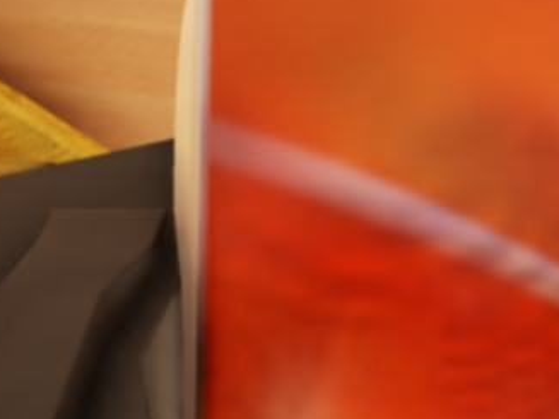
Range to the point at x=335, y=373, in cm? 5.9 centimetres
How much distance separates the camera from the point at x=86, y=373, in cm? 5.1 centimetres
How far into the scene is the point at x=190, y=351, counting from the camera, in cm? 6.1 centimetres
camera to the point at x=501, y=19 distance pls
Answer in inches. 2.4 inches
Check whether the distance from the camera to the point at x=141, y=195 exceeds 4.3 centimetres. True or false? true
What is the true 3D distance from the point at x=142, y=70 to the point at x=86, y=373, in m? 0.122 metres
